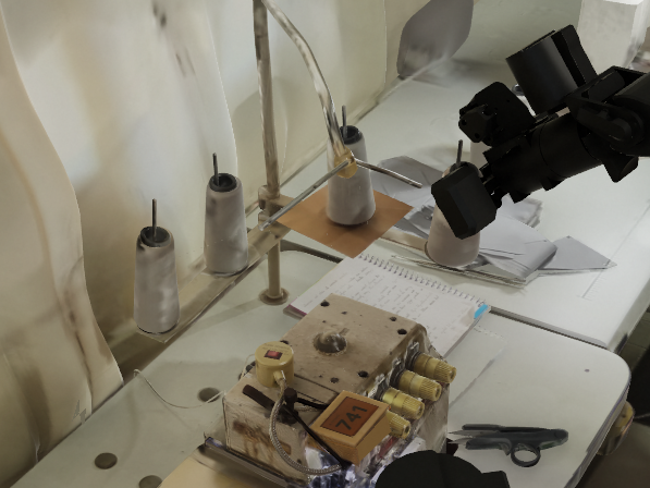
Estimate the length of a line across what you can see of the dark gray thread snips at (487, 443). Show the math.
Physical size ≈ 10.3 cm
Edges: (451, 441), (548, 448)
Size in pixels = √((548 - 451)² + (448 - 441)²) = 97 px
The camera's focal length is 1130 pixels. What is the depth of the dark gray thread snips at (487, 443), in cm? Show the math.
Depth = focal length × physical size / size in pixels = 1130 × 10.3 / 97 = 120.0 cm
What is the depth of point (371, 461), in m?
1.094
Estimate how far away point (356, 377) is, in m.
1.045
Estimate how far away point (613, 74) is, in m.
1.017
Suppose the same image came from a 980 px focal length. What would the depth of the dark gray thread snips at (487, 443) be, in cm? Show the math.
Depth = focal length × physical size / size in pixels = 980 × 10.3 / 97 = 104.1 cm
